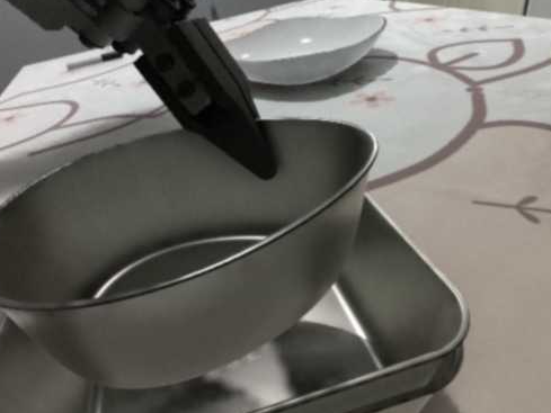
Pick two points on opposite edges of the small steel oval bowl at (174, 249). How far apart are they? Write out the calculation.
Real size ≈ 8.7 cm
Edges: (4, 311), (364, 191)
Size in the image = √((364 - 4)² + (311 - 191)²) = 379 px
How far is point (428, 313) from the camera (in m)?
0.114
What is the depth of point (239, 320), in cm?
9.6
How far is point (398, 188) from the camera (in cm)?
24.2
